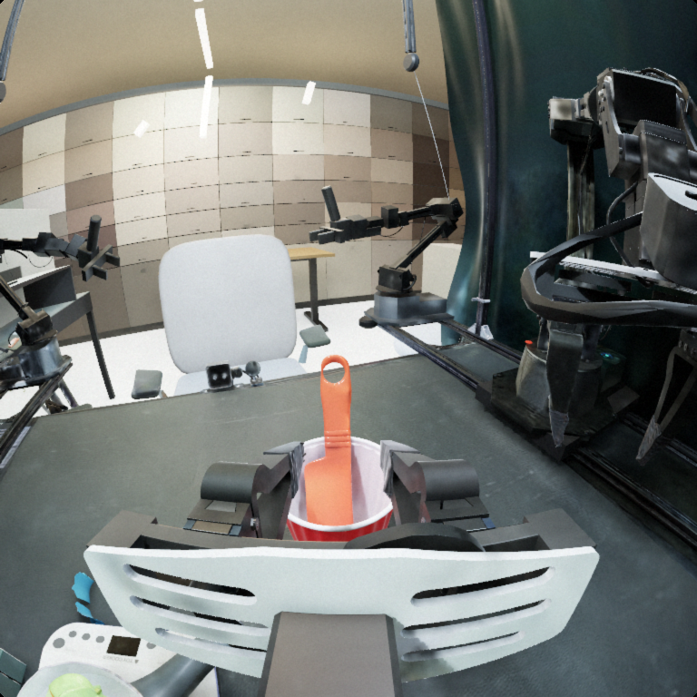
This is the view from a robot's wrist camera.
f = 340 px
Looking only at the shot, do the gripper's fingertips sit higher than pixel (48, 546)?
yes

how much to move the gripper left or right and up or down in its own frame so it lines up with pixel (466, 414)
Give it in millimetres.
right by 189 mm and down by 80 mm

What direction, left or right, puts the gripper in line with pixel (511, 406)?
right

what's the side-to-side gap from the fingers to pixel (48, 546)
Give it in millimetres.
left by 333 mm

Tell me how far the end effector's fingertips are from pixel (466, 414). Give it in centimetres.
approximately 37.2 cm

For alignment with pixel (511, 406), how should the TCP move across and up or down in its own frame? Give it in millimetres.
right by 233 mm and down by 52 mm

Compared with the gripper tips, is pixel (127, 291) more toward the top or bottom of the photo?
top

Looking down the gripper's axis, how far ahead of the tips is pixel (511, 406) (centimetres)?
approximately 24.9 cm

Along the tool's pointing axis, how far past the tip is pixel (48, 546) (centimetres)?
approximately 2.4 cm

